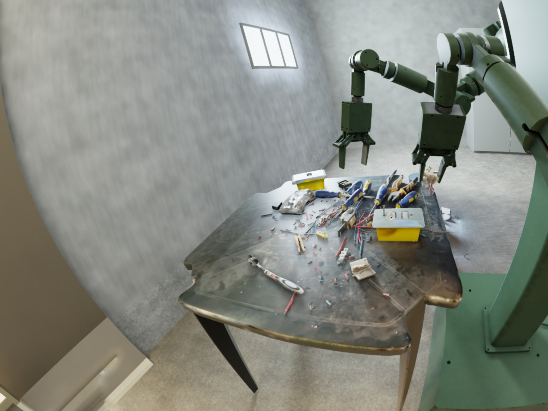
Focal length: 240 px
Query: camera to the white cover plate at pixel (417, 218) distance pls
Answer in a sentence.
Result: From the viewpoint of this photo, the white cover plate at pixel (417, 218) is 440 millimeters away.
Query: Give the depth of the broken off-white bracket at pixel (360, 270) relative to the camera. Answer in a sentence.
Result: In this image, the depth of the broken off-white bracket at pixel (360, 270) is roughly 423 millimeters.
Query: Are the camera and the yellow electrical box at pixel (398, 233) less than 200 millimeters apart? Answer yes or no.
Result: No
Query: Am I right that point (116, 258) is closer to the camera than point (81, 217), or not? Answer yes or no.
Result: No
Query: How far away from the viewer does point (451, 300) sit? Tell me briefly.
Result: The z-distance from the camera to point (451, 300) is 295 millimeters.
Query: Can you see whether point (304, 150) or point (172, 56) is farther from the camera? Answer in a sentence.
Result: Comparing how far point (304, 150) and point (172, 56) are from the camera, the farther is point (304, 150).
